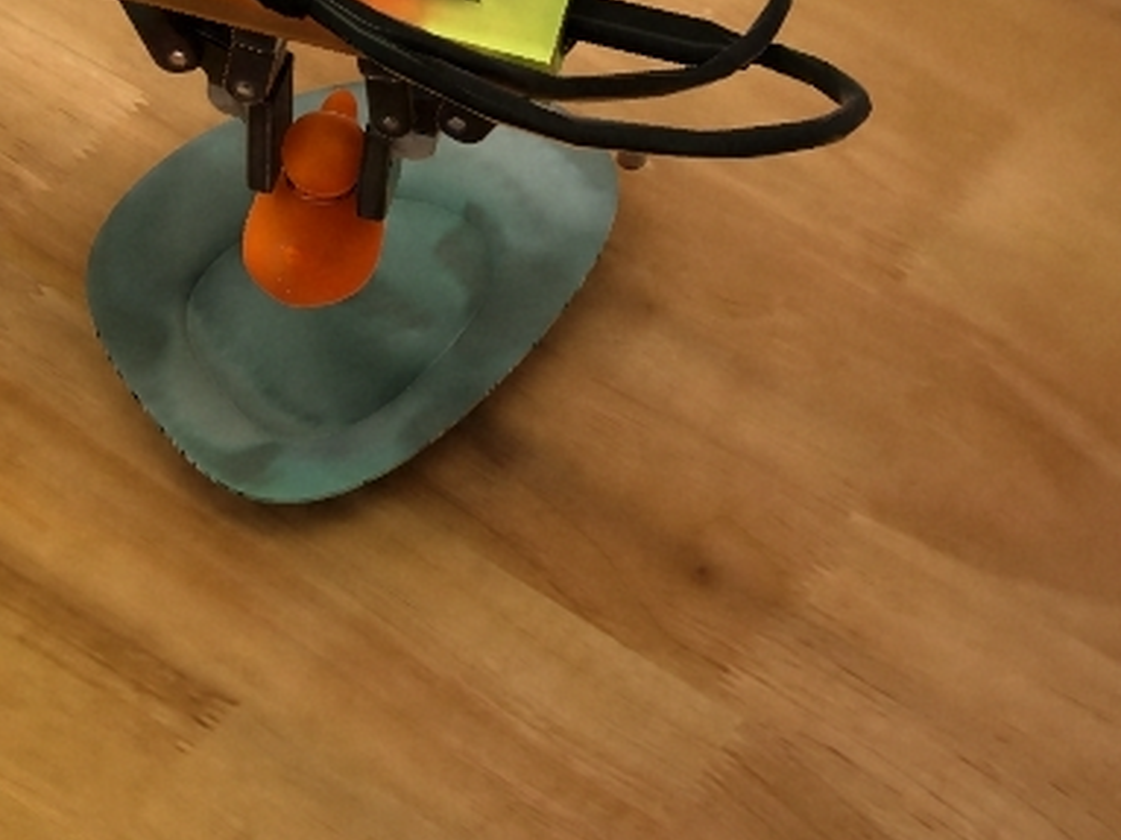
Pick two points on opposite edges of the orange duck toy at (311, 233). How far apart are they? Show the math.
True size ≈ 5.0 cm
Endpoints: (287, 129), (329, 304)
Size in the image = √((329 - 287)² + (304 - 129)²) = 180 px
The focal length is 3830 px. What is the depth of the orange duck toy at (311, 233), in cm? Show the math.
Distance = focal length × true size / size in the image = 3830 × 5.0 / 180 = 106.4 cm
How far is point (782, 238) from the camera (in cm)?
112.2
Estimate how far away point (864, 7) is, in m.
1.181
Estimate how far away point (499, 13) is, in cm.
85.1
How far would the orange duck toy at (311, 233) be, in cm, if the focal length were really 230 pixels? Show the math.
Distance = focal length × true size / size in the image = 230 × 5.0 / 180 = 6.4 cm
